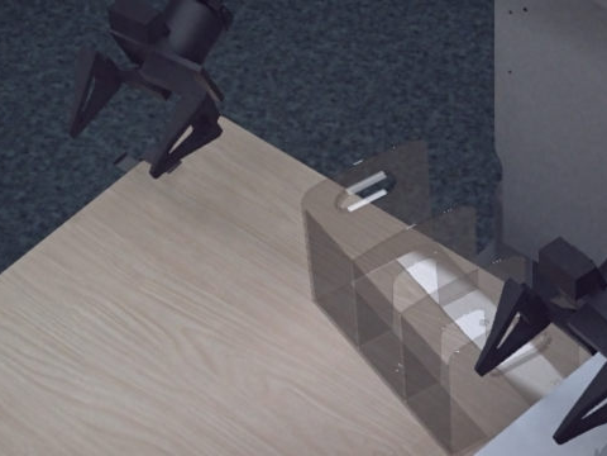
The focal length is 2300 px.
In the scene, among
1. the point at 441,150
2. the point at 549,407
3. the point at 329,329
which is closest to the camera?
the point at 549,407

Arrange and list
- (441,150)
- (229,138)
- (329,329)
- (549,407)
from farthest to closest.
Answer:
(441,150) > (229,138) > (329,329) > (549,407)

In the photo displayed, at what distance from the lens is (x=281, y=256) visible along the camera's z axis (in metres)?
2.255

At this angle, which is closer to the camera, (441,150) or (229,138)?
(229,138)

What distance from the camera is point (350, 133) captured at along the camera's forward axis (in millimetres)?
3287

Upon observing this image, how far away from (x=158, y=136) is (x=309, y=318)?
1.152 m

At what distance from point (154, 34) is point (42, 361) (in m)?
0.368

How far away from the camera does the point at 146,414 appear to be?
2128 millimetres

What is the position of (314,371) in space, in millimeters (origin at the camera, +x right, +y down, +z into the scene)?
(10, 134, 2152)

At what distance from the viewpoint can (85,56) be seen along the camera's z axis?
2.063m

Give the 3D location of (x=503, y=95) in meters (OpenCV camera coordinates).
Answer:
(0.195, -0.129, 2.244)

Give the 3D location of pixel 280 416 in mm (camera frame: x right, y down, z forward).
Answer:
(-22, 173, 2117)

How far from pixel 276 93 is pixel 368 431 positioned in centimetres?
131.7

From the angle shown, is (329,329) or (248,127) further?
(248,127)

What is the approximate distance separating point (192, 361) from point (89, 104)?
0.266m

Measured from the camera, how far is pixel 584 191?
7.372ft

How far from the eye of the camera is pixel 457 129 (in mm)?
3279

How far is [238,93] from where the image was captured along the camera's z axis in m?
3.360

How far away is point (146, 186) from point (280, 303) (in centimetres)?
21.5

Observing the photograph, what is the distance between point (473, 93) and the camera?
333.0 centimetres

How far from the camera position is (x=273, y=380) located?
2147mm

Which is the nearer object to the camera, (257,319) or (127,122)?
(257,319)

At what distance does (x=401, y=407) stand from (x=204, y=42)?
0.380 m
